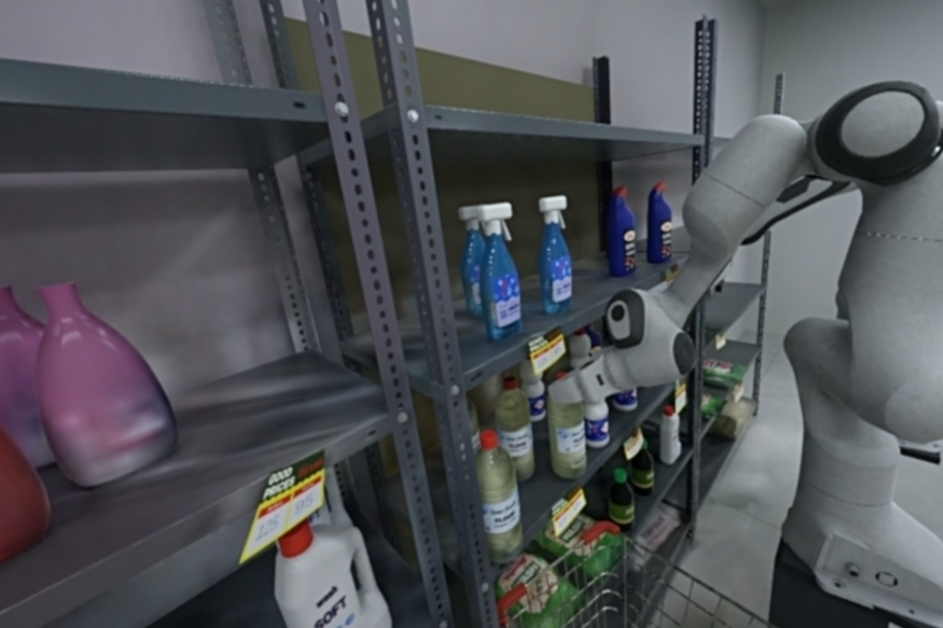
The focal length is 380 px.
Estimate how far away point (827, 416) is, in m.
0.583
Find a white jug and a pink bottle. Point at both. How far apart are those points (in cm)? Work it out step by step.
White jug: at (321, 627), depth: about 49.4 cm
Pink bottle: at (96, 408), depth: about 39.9 cm
Gap in the image plane: about 36.9 cm
Depth gap = 49.4 - 39.9 = 9.5 cm
Total distance = sqrt(gap in the image plane^2 + depth gap^2) = sqrt(36.9^2 + 9.5^2) = 38.1 cm
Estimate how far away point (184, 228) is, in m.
0.652
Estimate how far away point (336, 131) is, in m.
0.412
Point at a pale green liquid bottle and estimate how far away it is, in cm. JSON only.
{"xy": [569, 424], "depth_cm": 82.9}
